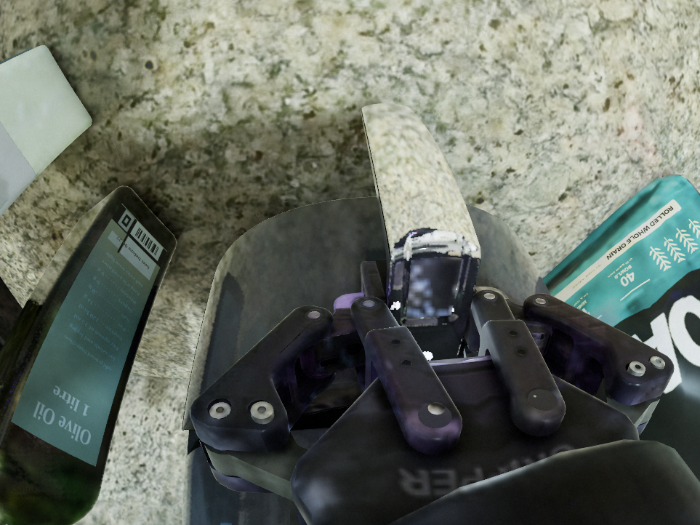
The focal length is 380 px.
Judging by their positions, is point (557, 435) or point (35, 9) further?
point (35, 9)

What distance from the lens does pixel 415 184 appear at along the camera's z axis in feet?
0.427

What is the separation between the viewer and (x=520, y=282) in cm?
19.9

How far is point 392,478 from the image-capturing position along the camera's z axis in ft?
0.208

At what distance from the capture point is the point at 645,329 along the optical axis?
0.223m

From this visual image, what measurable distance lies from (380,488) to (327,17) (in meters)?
0.224

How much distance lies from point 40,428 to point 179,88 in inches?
8.42

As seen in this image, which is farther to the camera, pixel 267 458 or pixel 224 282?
pixel 224 282

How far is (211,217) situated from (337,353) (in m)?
0.204

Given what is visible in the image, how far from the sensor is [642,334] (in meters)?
0.224

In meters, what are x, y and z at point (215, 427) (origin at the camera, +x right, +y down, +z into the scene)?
(-0.029, 0.036, 0.073)

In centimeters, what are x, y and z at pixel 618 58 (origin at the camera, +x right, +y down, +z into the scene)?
(19.5, -14.7, 19.6)

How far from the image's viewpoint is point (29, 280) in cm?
31.8

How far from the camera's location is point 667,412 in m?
0.196

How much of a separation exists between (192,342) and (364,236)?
11.23 inches

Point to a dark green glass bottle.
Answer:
[25,471]

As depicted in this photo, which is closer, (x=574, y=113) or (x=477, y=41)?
(x=477, y=41)

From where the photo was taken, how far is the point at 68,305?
0.171 metres
